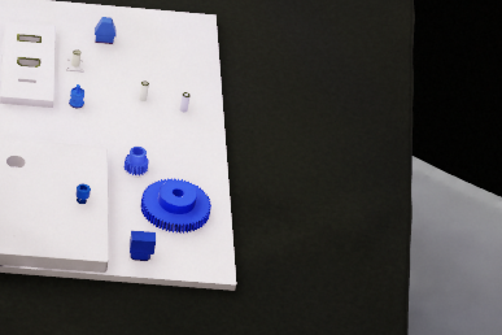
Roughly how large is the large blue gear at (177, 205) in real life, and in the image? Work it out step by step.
Physical size: about 6.1 cm
Edge pixels: (141, 198), (210, 212)
Apparent size = sqrt((210 - 141)^2 + (212 - 198)^2) = 70 px
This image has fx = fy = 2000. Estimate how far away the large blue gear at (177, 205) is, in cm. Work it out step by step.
Distance = focal length * physical size / apparent size = 2000 * 6.1 / 70 = 174.3 cm
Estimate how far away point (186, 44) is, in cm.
194.9
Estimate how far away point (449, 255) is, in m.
2.90
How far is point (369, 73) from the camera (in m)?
1.96
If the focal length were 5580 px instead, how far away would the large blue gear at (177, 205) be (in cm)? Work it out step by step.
Distance = focal length * physical size / apparent size = 5580 * 6.1 / 70 = 486.3 cm
